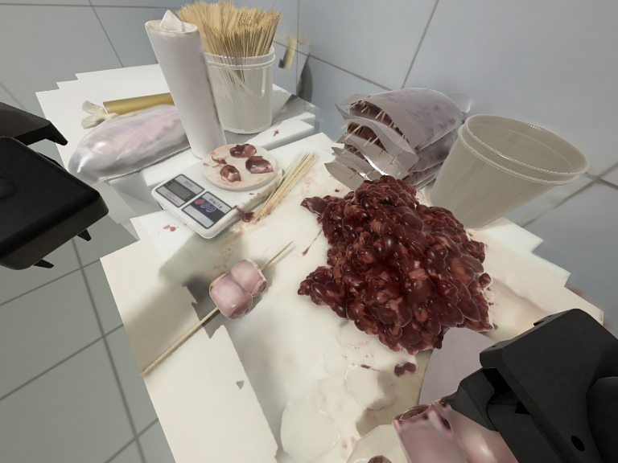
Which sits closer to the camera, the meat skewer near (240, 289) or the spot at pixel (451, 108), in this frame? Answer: the meat skewer near (240, 289)
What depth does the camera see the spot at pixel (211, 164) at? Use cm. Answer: 39.8cm
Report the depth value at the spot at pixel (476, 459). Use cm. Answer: 13.2cm
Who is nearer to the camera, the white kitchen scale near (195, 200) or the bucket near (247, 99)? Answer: the white kitchen scale
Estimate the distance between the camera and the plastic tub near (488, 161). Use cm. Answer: 31.0cm
